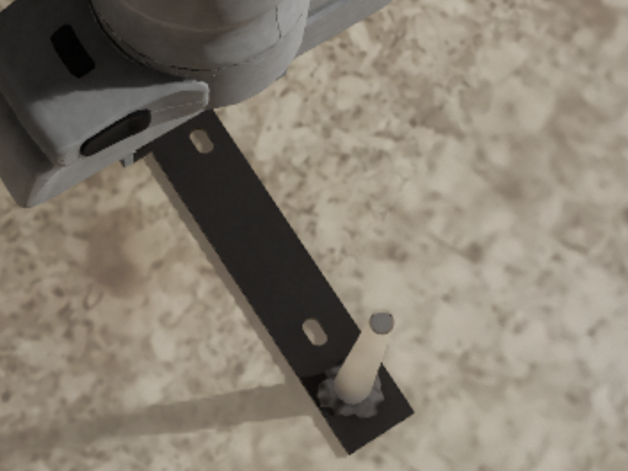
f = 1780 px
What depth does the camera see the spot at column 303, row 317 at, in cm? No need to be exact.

88

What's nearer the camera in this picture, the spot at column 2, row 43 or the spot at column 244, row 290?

spot at column 2, row 43

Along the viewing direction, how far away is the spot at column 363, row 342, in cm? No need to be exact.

76

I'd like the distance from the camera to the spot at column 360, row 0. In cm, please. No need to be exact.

78

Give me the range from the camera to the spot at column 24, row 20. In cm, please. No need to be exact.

70

